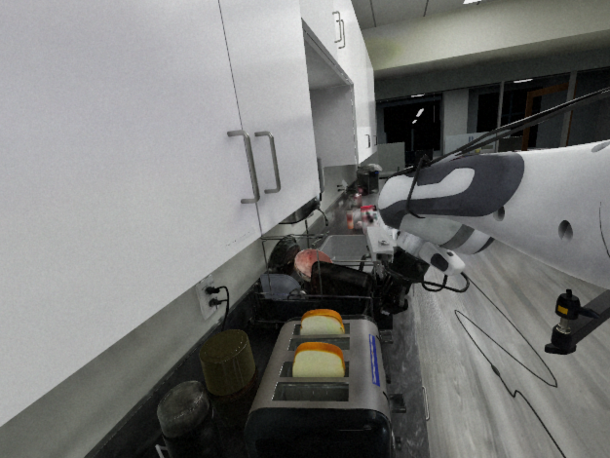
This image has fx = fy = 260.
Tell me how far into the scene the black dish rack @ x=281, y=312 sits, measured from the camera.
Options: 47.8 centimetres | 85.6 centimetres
85.6 centimetres
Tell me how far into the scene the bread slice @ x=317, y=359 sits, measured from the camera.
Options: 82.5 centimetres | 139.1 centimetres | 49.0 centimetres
49.0 centimetres
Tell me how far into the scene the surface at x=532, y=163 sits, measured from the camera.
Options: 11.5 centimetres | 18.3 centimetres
18.3 centimetres
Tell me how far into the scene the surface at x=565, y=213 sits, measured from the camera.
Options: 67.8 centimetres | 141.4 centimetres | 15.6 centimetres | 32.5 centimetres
15.6 centimetres
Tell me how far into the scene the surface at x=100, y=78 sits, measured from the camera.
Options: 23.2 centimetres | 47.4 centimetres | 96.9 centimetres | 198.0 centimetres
23.2 centimetres
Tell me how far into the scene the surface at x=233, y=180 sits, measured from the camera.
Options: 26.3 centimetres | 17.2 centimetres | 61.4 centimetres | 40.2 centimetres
40.2 centimetres
